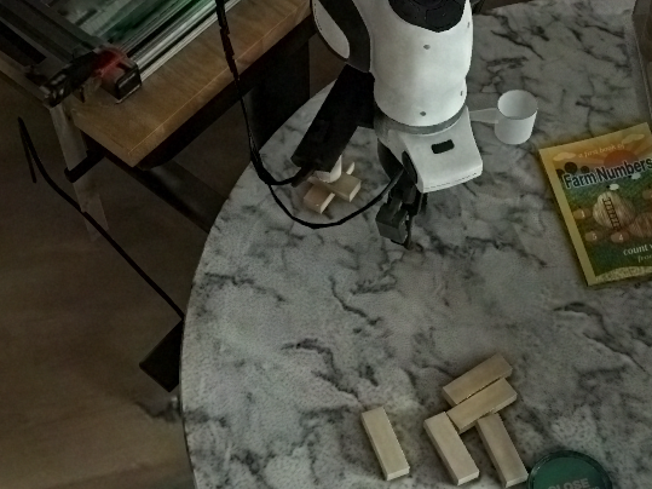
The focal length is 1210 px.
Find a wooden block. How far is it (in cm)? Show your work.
Pixel: (500, 370)
Edges: (446, 400), (506, 362)
Apparent span = √((506 − 446)² + (400 − 362)²) = 71 px
Real span ≈ 7.7 cm
Distance = focal length × real span ÷ apparent span = 1210 × 7.7 ÷ 71 = 131.2 cm
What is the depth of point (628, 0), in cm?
155.3
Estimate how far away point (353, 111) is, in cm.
120.1
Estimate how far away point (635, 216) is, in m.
1.378
